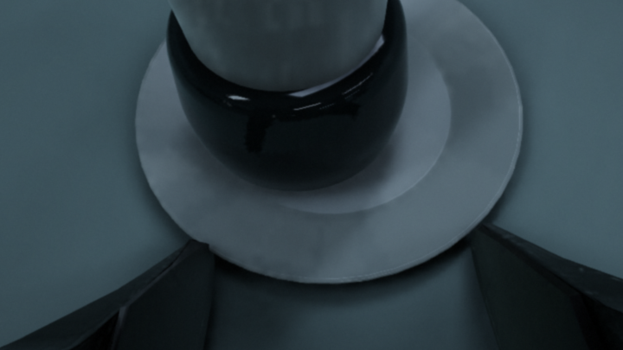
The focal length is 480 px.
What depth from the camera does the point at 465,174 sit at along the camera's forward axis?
0.15m

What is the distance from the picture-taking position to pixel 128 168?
172 millimetres

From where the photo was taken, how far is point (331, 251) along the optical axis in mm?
146

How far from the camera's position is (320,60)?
0.365 feet

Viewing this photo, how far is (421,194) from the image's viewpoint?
15.5cm

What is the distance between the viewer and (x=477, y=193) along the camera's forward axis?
0.15m

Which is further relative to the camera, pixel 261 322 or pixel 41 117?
pixel 41 117

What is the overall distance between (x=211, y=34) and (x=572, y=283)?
0.294 ft

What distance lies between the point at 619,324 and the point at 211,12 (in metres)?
0.09

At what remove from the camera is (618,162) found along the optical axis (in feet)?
0.53

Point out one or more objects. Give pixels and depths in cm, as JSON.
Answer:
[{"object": "small dark pot", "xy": [218, 111], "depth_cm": 12.4}]

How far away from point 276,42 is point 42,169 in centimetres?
11.3

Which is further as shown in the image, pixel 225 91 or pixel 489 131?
pixel 489 131

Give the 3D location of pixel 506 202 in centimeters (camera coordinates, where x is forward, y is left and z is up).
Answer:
(15.6, -6.6, -0.9)

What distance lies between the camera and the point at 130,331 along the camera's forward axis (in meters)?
0.09

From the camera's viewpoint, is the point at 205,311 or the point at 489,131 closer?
the point at 205,311

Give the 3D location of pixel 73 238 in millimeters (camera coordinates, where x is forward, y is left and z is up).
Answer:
(161, 76, -21)

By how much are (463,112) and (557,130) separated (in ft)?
0.12
